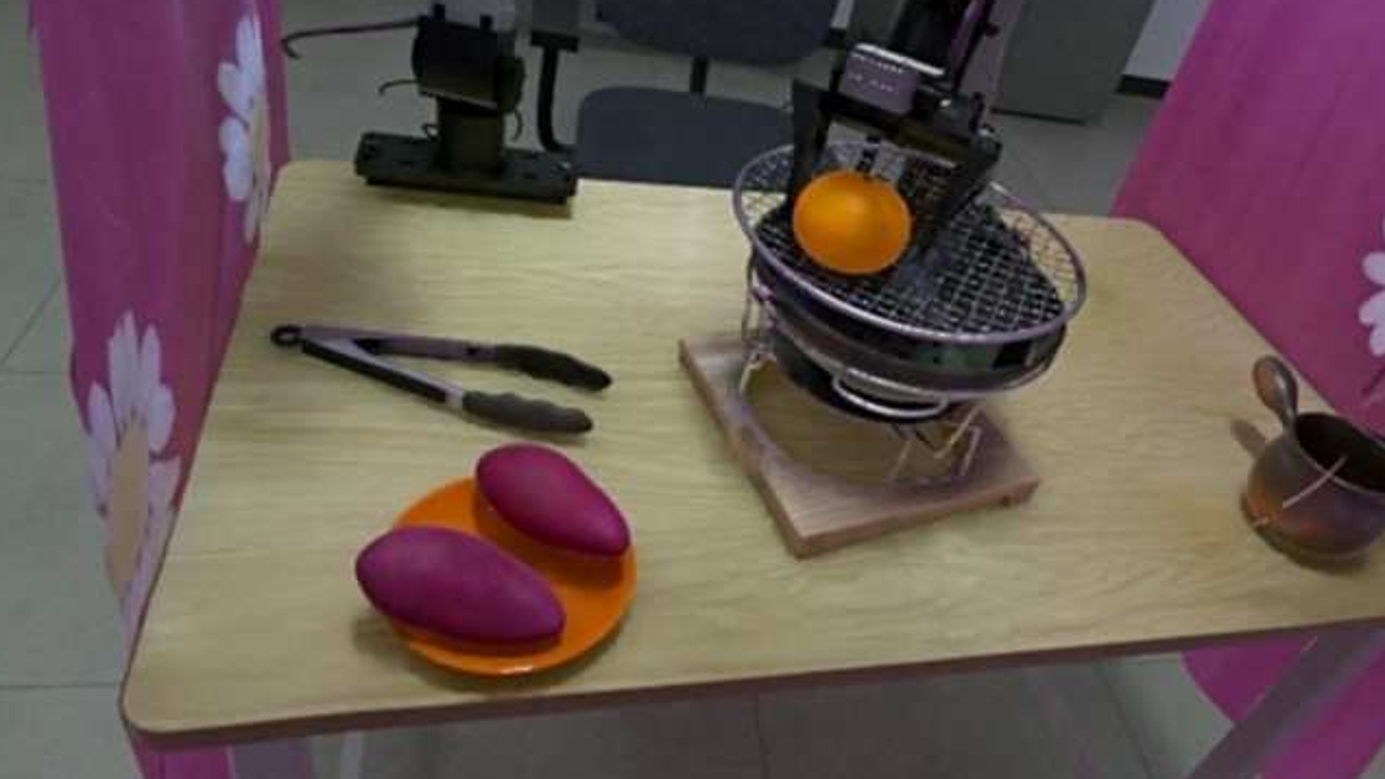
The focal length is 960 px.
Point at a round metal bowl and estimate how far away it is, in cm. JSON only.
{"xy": [923, 391], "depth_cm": 61.3}
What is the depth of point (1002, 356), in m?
0.642
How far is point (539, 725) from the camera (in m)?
1.315
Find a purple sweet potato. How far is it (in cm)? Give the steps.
Location: (494, 592)
Edges: (357, 555), (566, 618)
Size in pixels = √((566 − 357)² + (618 − 555)²) = 218 px
Real size ≈ 11.8 cm
Depth = focal length × real size ÷ size in pixels = 960 × 11.8 ÷ 218 = 52.0 cm
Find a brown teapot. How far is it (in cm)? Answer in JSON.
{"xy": [1346, 529], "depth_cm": 73.8}
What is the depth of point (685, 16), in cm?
176.0
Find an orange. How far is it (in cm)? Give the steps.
Location: (827, 223)
Edges: (793, 221), (909, 221)
Size in pixels = 909 − 793 = 116 px
Real size ≈ 7.3 cm
Depth = focal length × real size ÷ size in pixels = 960 × 7.3 ÷ 116 = 60.4 cm
